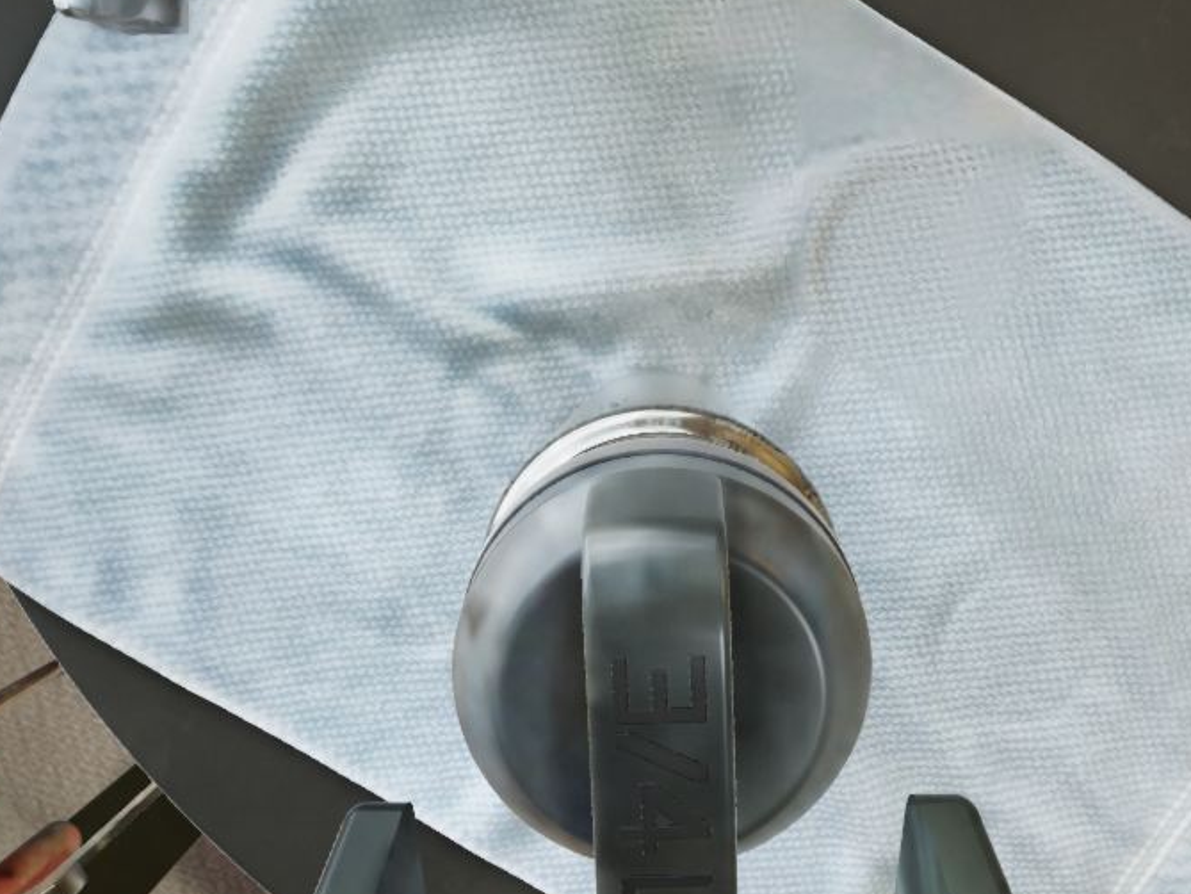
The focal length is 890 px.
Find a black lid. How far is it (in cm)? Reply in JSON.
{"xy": [629, 659], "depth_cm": 11.6}
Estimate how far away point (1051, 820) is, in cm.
42.3
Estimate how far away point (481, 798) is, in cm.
41.9
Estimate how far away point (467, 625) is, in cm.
15.4
